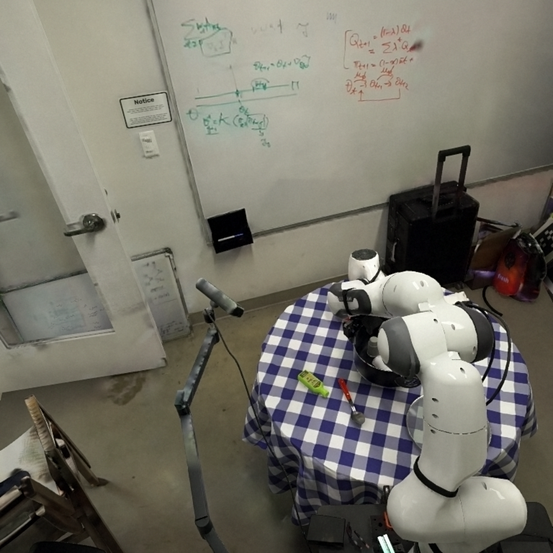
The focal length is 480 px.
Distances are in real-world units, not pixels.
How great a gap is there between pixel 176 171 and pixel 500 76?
1.735m

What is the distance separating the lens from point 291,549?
1941mm

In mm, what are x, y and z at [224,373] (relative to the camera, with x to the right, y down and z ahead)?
(-291, 540, 2675)

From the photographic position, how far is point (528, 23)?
92.09 inches

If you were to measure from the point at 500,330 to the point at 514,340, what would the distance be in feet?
3.342

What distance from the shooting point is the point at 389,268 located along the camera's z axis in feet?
9.721

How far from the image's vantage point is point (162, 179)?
236.6 centimetres

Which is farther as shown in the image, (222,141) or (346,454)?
(222,141)

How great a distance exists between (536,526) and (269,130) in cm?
188.3

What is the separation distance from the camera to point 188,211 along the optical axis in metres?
2.509

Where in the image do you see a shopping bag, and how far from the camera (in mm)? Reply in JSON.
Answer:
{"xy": [519, 273], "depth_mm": 2692}

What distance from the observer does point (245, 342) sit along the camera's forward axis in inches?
111.67

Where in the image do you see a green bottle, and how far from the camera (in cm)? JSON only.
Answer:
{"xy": [314, 384], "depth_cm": 161.5}

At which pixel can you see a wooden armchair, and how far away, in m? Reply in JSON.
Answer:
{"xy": [18, 491], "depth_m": 1.283}

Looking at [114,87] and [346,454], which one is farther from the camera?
[114,87]

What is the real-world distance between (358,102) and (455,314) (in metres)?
1.724

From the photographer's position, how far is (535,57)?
245.9cm

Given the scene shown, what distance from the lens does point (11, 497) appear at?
1.273 m

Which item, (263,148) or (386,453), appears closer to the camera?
(386,453)

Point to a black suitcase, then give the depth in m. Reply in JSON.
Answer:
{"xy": [438, 234], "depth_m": 2.646}

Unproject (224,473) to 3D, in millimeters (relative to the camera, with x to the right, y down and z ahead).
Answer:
(-242, 912, 2223)
